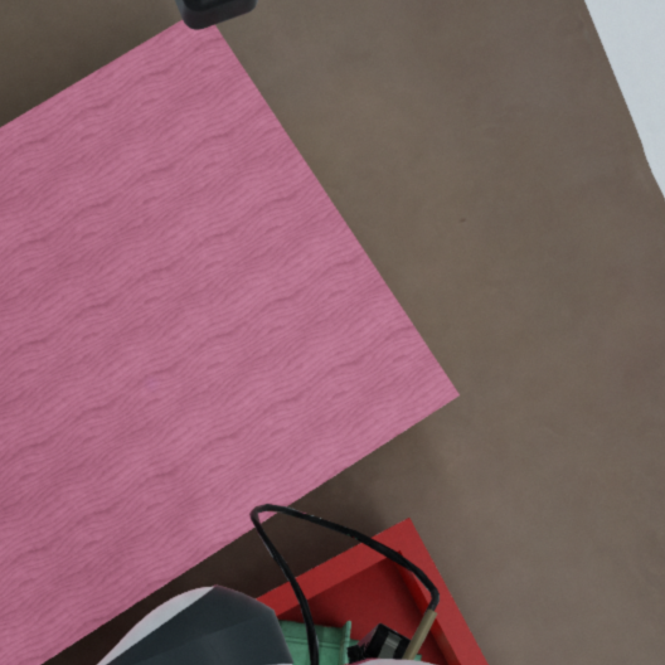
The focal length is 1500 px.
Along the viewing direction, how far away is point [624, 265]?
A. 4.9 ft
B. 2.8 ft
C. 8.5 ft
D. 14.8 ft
A. 4.9 ft

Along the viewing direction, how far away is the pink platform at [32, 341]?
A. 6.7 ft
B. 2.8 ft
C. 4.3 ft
C. 4.3 ft

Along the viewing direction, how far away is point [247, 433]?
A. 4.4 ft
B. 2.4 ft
A. 4.4 ft

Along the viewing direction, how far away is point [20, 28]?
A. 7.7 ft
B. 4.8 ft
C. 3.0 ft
B. 4.8 ft

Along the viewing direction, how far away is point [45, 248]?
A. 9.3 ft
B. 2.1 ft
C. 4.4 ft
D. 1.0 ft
C. 4.4 ft

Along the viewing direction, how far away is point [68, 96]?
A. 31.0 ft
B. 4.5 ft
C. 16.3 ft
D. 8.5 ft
B. 4.5 ft

